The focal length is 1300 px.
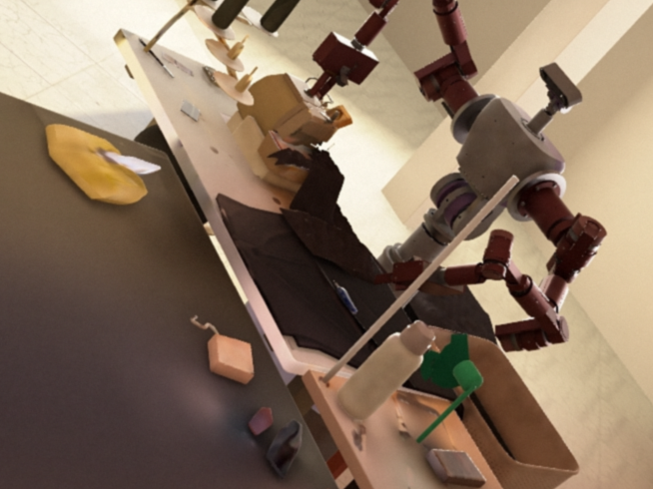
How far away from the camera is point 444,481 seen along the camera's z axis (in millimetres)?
2771

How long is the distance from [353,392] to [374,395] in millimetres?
45

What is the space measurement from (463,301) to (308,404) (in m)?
1.268

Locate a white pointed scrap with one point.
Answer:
(143, 166)

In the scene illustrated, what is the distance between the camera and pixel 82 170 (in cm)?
273.9

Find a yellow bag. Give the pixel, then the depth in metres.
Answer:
[94, 176], 2.745 metres

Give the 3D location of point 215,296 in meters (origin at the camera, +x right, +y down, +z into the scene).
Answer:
(-0.238, 0.112, 2.780)

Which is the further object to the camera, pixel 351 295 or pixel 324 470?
pixel 351 295

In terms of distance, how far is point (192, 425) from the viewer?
2363mm

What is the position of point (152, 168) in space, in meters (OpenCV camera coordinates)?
(-0.391, -0.171, 2.918)

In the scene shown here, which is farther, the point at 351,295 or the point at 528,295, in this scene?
the point at 351,295

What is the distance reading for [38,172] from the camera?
2.676 metres

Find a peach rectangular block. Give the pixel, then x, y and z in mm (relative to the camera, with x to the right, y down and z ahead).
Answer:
(232, 358), at (-187, 226, 2572)

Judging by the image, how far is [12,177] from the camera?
8.508ft

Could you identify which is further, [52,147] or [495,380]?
[495,380]

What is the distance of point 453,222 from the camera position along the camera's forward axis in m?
3.717

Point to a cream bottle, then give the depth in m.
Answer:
(396, 369), 2.665 m

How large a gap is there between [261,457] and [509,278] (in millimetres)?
776

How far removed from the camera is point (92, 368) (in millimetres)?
2290

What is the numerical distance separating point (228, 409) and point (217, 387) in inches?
2.19

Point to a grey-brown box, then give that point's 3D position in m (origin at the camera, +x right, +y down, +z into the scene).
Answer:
[459, 468], at (0.290, 0.488, 2.821)

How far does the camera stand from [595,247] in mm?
3347
